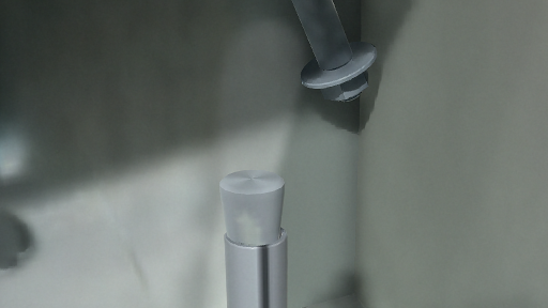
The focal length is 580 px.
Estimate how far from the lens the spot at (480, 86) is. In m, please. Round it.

0.12 meters

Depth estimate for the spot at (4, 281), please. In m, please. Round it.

0.16 meters

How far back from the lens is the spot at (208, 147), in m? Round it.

0.17 meters

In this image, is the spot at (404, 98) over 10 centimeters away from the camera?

Yep

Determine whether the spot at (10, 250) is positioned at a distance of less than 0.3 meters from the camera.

Yep

